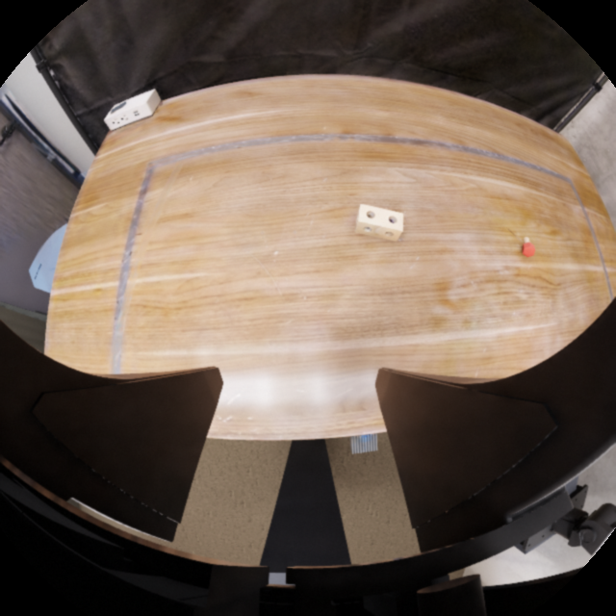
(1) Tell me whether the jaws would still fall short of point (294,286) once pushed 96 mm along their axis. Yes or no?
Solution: yes
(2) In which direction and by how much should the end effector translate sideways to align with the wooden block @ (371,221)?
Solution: 86 mm to the right
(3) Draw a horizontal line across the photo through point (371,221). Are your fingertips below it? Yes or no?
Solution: yes
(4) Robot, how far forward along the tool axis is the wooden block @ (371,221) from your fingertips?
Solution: 247 mm
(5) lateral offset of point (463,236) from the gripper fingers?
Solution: 247 mm to the right
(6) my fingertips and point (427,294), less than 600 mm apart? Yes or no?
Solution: yes
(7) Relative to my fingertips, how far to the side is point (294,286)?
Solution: 13 mm to the left
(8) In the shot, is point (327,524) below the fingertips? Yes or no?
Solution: yes
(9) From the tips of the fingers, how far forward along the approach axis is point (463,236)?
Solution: 272 mm
